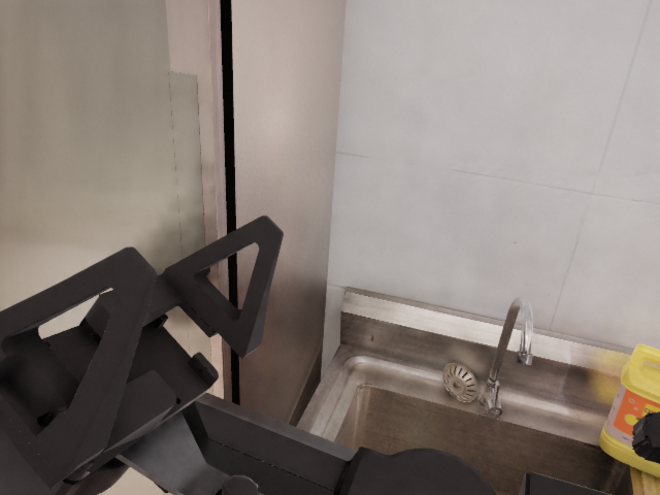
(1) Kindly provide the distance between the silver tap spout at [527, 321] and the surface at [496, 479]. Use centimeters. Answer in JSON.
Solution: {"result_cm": 43.9}
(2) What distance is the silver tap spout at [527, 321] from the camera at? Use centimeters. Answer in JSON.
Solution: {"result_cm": 89.2}
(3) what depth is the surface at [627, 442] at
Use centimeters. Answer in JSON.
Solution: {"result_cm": 99.7}
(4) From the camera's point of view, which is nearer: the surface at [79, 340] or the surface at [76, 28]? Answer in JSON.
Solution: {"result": "surface at [79, 340]"}
